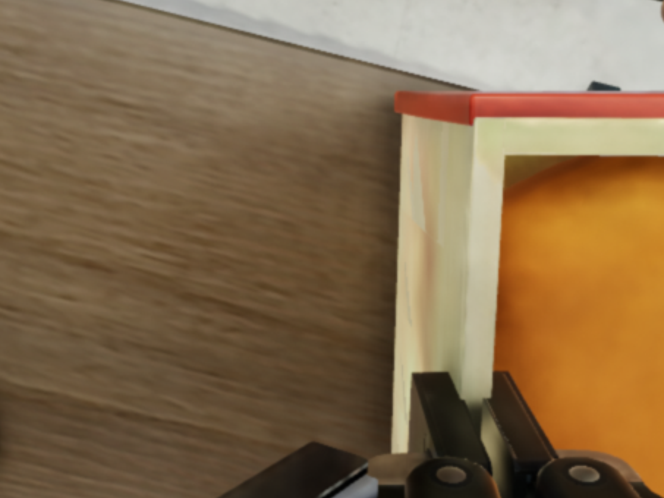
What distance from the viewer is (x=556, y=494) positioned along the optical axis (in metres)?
0.121

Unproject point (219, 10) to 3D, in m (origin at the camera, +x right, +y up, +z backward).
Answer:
(-0.111, 0.234, -0.910)

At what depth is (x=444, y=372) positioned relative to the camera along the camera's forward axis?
0.545ft

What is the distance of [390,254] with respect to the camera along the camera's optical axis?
0.249 meters

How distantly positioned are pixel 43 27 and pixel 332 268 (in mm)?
97

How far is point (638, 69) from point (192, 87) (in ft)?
2.584

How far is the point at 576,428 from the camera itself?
180mm

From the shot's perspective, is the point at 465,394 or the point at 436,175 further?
the point at 436,175

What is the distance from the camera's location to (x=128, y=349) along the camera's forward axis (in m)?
0.250

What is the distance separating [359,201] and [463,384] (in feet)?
0.325

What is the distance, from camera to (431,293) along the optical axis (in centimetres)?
18.6

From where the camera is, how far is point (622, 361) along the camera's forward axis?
7.02 inches

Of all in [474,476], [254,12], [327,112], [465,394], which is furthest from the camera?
[254,12]

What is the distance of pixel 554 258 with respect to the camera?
0.181 m

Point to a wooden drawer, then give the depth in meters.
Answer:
[433,270], 0.185 meters

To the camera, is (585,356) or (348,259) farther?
(348,259)

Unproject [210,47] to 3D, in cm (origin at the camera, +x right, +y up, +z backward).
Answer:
(-3.1, 5.2, -23.7)
